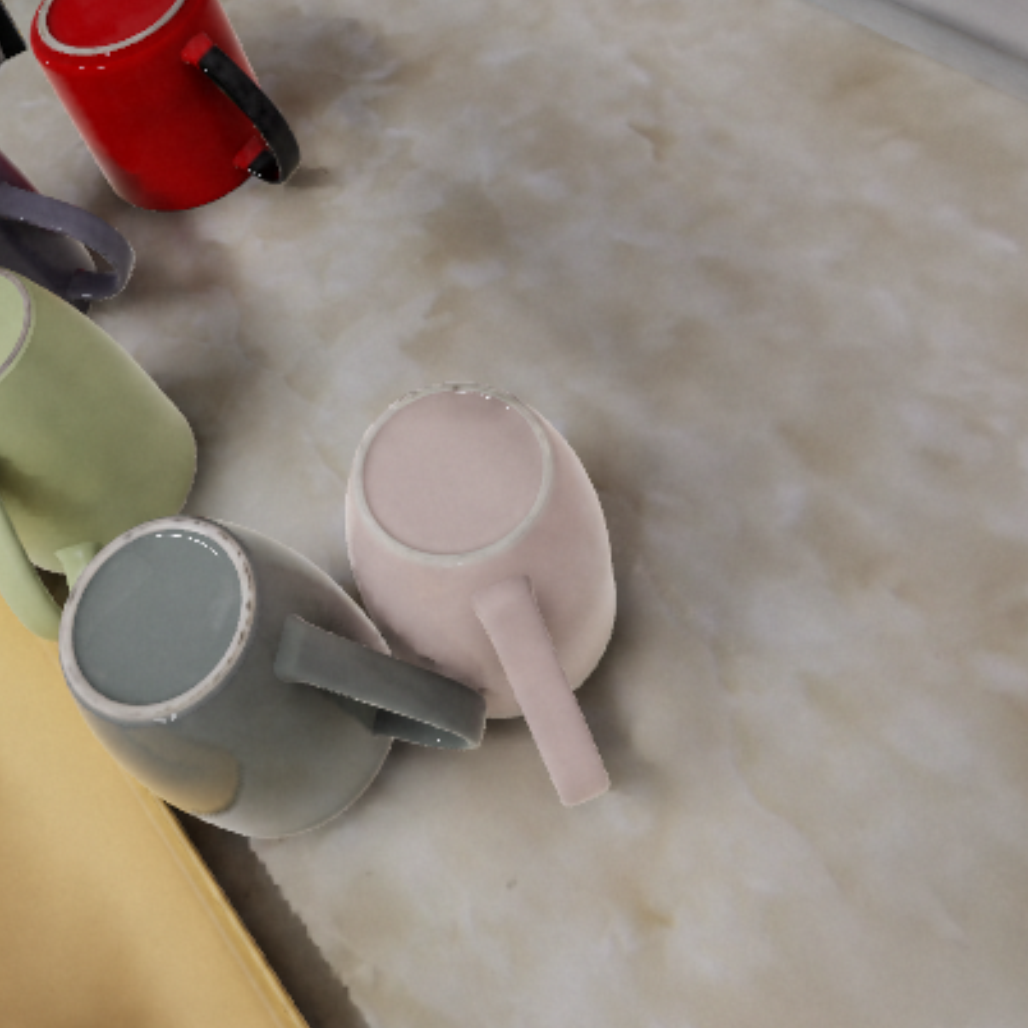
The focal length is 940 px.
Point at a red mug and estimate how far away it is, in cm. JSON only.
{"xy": [147, 16], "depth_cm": 39.7}
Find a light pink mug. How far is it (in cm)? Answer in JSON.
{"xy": [436, 551], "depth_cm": 23.0}
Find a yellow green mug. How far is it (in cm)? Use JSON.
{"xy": [101, 443], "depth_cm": 31.5}
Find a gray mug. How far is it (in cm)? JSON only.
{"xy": [244, 707], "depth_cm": 22.9}
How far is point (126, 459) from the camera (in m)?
0.328
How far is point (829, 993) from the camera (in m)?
0.254
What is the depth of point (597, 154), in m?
0.424
